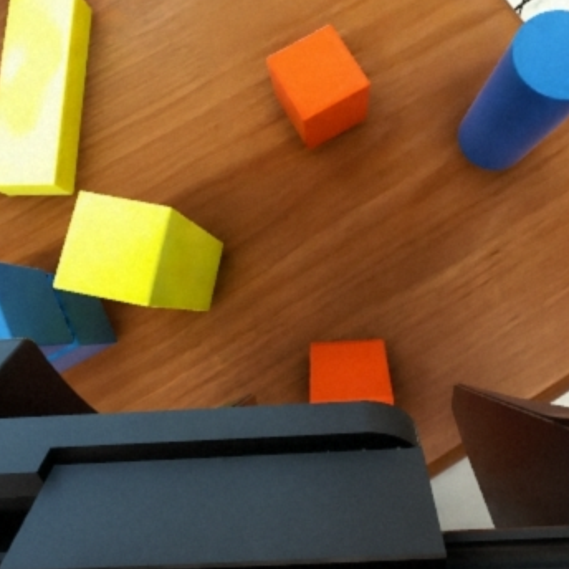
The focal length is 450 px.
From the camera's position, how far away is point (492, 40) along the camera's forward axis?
18.3 centimetres

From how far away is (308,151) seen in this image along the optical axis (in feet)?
0.618

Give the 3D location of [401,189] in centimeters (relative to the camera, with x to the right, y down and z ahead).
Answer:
(4.9, -4.0, 18.2)

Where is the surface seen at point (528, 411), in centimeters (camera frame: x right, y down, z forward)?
(5.3, 2.7, 9.7)

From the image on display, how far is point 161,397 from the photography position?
187mm

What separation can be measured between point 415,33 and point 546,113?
8.9cm

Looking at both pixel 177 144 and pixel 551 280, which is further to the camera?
pixel 177 144

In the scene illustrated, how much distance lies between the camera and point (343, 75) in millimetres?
158

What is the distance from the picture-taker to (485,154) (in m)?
0.166

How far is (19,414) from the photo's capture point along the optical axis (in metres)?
0.051

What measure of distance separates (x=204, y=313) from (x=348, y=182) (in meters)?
0.080

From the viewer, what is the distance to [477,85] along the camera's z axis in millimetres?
182

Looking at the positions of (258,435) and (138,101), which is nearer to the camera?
(258,435)

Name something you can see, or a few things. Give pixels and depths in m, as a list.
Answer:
- red cube [326,68]: 0.159 m
- blue cylinder [510,121]: 0.138 m
- yellow flat block [42,37]: 0.191 m

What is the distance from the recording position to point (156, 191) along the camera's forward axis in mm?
195

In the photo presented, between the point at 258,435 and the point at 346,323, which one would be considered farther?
the point at 346,323

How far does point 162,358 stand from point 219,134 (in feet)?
0.317

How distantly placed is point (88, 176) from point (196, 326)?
8.2cm
